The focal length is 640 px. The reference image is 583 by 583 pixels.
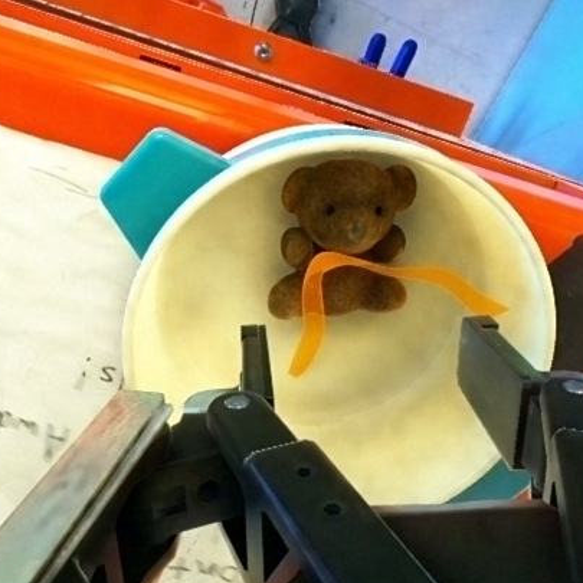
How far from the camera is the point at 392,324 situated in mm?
245

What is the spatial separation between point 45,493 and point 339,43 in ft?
3.80

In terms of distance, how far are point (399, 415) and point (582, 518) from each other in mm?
161

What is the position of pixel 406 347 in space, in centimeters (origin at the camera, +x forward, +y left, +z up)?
(24.9, -4.4, -2.1)

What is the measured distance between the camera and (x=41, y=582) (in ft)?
0.26

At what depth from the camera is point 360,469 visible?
0.23m

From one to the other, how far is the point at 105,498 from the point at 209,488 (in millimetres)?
32

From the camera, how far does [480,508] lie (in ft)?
0.32

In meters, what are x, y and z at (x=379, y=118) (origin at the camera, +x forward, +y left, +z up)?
(0.563, -0.076, 0.153)

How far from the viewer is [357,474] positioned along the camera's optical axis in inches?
8.95

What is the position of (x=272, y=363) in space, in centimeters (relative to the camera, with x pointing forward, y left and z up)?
(24.7, 0.8, -2.8)

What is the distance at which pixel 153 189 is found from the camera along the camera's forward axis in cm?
16.6

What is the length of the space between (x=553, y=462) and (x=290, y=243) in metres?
0.12

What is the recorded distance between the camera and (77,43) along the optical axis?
0.761ft

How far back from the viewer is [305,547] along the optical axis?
0.08 m

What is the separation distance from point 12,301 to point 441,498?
6.50 inches

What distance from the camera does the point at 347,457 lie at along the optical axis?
9.30 inches
